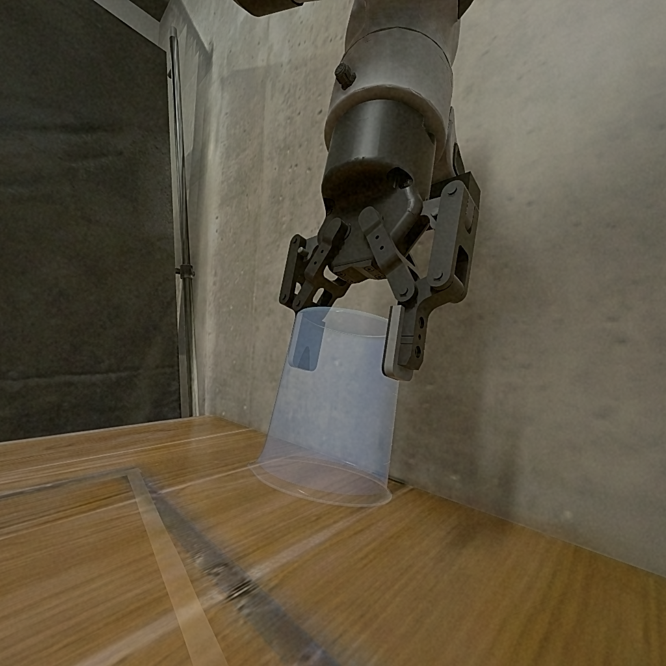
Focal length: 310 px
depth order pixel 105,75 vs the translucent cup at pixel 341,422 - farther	Pixel 105,75
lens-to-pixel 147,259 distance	27 inches
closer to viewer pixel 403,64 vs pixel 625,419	Pixel 403,64
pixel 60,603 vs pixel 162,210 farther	Pixel 162,210
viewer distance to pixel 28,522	10 inches
